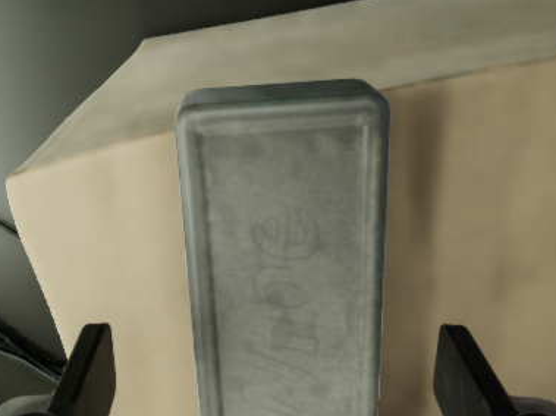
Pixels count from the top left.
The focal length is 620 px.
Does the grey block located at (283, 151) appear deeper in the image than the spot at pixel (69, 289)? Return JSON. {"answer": false}
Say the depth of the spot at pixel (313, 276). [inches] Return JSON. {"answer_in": 6.4}
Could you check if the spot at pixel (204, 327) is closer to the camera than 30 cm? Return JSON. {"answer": true}
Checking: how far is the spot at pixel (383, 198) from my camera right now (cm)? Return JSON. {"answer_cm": 15.5}
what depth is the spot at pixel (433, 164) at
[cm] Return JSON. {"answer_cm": 18.2}
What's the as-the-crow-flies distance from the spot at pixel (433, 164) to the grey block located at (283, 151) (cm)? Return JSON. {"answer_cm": 5.4}
